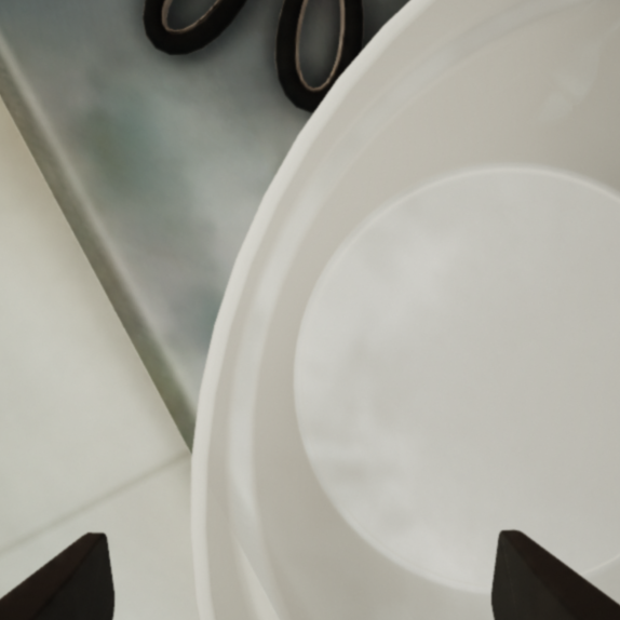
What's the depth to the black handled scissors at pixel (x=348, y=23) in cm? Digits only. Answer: 36.2
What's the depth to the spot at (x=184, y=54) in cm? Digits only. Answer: 36.4
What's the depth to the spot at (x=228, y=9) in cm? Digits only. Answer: 35.9
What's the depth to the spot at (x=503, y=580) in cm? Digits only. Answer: 11.0
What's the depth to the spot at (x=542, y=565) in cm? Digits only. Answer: 9.8
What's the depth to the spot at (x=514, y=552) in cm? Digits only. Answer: 10.4
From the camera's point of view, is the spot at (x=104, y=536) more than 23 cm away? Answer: No.
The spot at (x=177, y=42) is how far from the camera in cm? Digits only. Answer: 35.9
